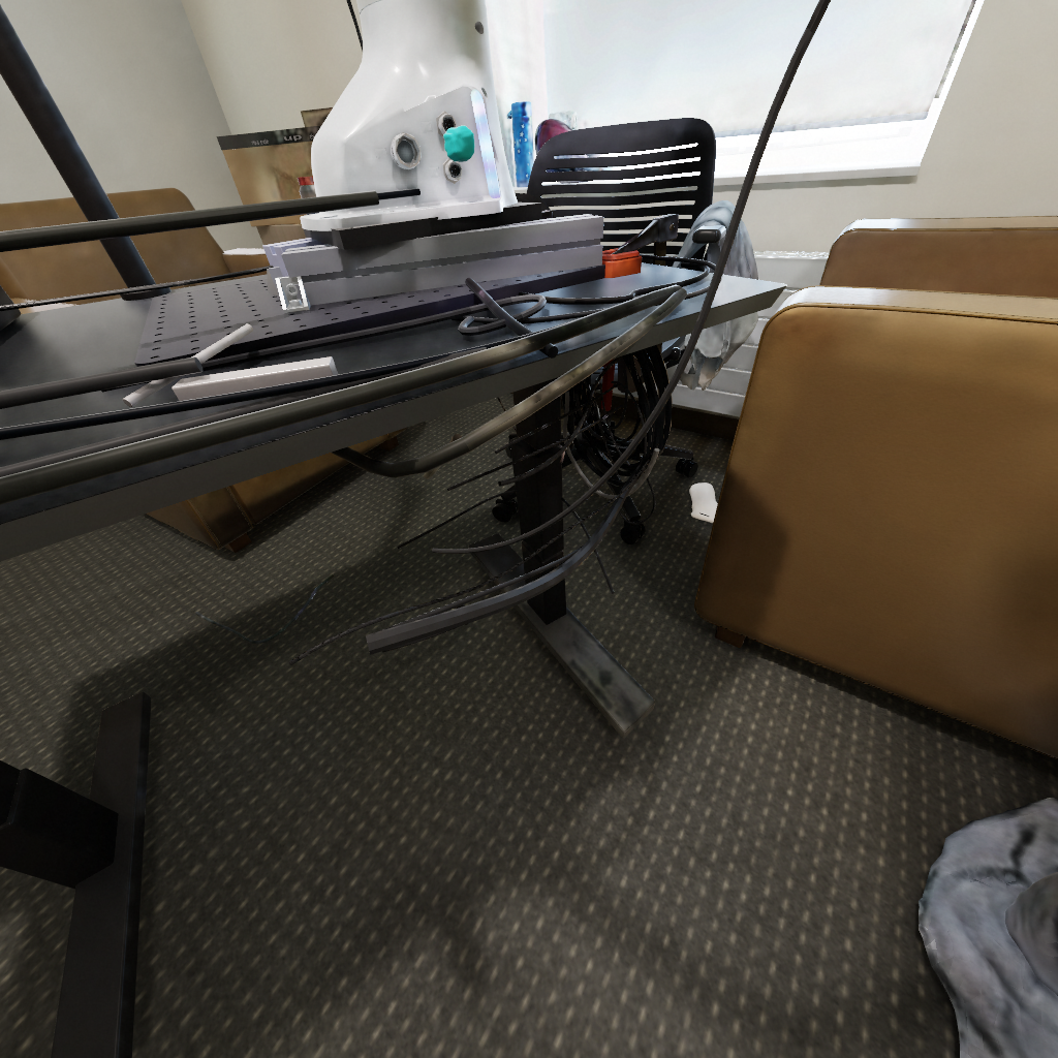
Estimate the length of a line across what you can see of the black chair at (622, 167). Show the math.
Physical size ≈ 45.0 cm
Endpoints: (534, 160), (714, 175)
Size in the image = √((714 - 534)² + (175 - 160)²) = 181 px
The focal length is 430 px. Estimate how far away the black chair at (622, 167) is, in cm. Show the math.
Distance from the camera = focal length · physical size / size in the image = 430 · 45.0 / 181 = 106.9 cm
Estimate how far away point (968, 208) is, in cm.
98.7
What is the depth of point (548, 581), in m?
0.336
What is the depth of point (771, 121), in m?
0.105
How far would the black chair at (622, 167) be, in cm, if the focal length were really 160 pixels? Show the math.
Distance from the camera = focal length · physical size / size in the image = 160 · 45.0 / 181 = 39.8 cm
